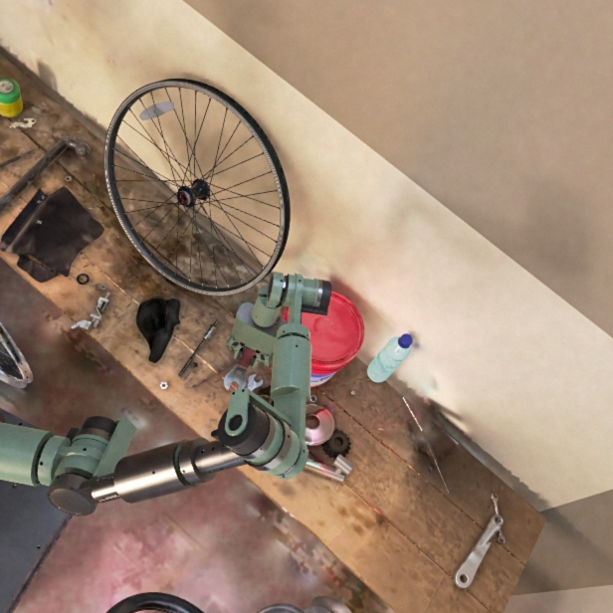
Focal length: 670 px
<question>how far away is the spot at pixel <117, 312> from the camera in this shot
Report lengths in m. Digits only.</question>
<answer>1.66</answer>
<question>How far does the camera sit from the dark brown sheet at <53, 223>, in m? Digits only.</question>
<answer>1.71</answer>
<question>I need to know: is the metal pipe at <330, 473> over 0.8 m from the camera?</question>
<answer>yes</answer>
